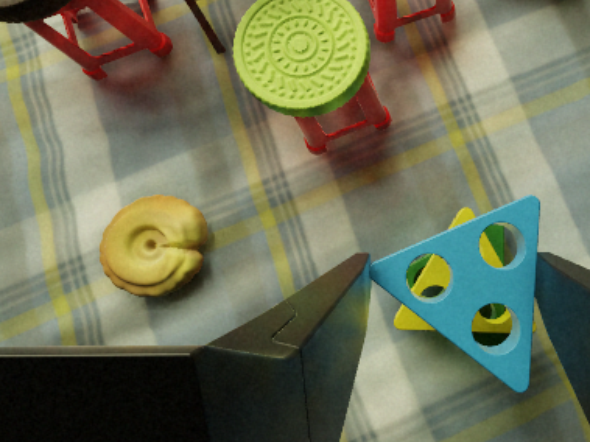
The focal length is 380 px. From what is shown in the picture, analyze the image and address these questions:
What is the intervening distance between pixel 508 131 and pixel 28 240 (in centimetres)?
21.0

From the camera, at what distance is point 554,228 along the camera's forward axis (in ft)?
0.433

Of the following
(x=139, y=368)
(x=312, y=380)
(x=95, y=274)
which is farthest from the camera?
(x=95, y=274)

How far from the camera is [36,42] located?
21.4 centimetres

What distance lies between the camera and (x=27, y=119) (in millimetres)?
211

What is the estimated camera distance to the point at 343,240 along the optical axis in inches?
6.38

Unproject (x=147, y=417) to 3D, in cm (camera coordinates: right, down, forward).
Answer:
(-1.1, 1.7, 4.3)

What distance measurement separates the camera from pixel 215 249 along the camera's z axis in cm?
18.0

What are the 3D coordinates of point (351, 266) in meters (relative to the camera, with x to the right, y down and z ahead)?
(0.016, 0.011, 0.094)

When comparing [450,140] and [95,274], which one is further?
[95,274]

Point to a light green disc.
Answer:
[277,45]

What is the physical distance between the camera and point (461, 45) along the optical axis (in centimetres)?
15.0

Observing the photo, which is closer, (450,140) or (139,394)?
(139,394)

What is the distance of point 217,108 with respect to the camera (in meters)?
0.183

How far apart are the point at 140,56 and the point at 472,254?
17.5 centimetres

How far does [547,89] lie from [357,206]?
10.0 centimetres

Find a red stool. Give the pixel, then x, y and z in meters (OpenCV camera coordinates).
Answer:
(105, 5), at (-0.064, -0.083, 0.165)

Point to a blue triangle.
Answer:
(458,318)

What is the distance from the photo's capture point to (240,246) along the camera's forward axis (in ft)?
0.580

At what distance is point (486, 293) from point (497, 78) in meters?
0.105
